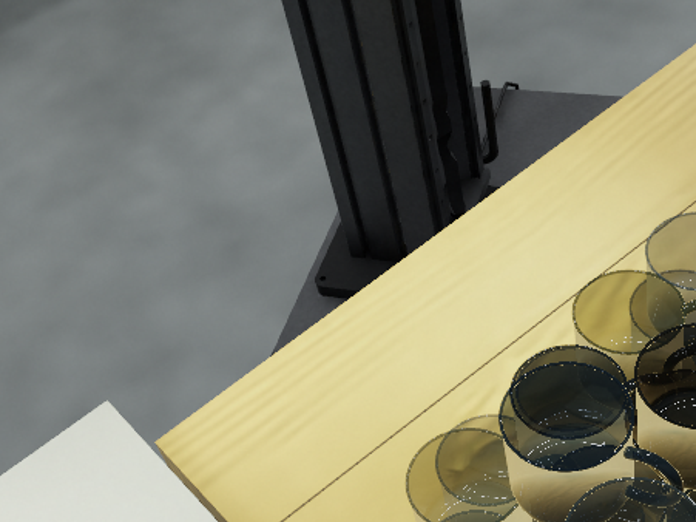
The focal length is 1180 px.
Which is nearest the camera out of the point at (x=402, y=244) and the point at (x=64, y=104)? the point at (x=402, y=244)
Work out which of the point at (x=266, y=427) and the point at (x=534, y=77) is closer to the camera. the point at (x=266, y=427)
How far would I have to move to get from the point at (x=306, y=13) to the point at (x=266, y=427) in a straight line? 1.5 feet
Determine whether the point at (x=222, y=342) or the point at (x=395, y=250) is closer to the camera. the point at (x=395, y=250)
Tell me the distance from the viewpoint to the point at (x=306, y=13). 3.4 feet
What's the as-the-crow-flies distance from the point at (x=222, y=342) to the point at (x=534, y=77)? 2.4 feet
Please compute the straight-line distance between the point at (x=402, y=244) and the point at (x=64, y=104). 4.0 feet
